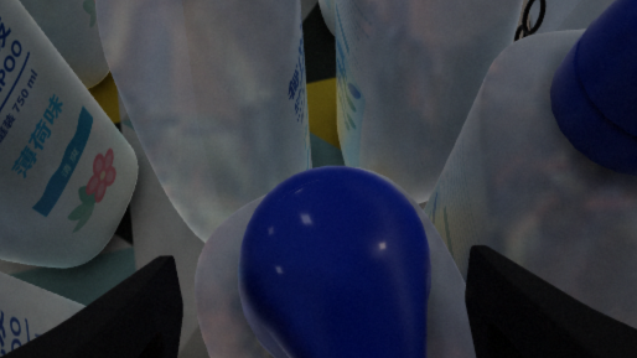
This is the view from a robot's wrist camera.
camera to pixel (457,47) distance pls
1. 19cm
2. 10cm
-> 1. 19cm
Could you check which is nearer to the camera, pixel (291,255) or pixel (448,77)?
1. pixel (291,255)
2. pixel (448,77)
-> 1. pixel (291,255)
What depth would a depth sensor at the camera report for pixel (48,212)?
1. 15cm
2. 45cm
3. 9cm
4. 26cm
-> 4. 26cm
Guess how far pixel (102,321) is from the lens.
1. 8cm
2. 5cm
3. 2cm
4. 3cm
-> 1. 8cm
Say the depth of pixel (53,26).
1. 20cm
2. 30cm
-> 2. 30cm
